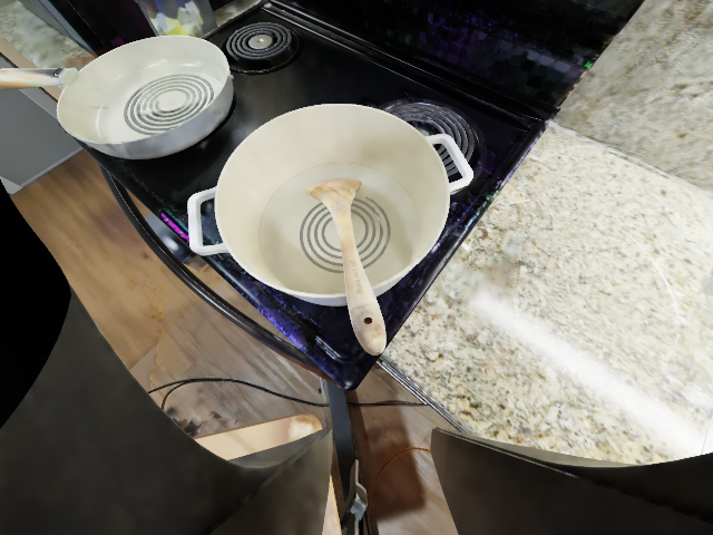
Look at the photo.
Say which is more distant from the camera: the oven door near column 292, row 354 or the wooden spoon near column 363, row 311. The oven door
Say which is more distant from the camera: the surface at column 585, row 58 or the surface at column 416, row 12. The surface at column 416, row 12
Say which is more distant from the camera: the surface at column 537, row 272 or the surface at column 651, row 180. The surface at column 651, row 180
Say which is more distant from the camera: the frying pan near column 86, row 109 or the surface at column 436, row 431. The frying pan near column 86, row 109
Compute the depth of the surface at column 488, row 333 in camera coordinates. 35.9 cm
